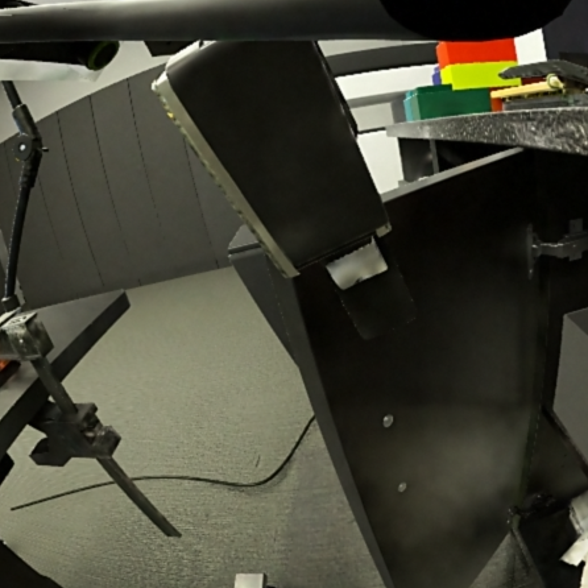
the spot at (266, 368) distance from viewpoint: 160.5 cm
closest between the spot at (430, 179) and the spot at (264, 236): the spot at (264, 236)
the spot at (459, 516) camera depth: 35.0 cm
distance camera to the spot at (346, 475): 22.1 cm
